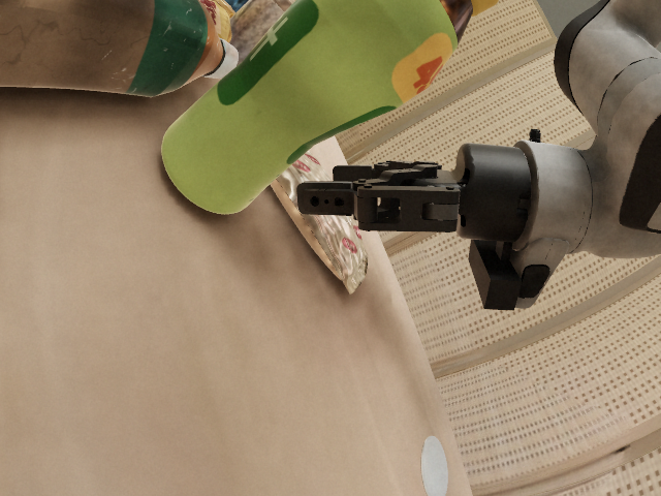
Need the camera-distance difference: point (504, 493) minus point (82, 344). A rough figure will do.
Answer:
Approximately 28 centimetres
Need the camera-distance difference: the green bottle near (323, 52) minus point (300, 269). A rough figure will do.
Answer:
Approximately -12 centimetres
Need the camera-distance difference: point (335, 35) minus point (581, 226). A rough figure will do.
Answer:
Approximately -7 centimetres
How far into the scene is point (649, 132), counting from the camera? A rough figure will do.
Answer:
Approximately 9 centimetres
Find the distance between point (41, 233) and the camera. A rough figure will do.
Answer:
Approximately 7 centimetres
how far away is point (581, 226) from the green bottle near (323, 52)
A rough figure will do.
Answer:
Approximately 20 centimetres
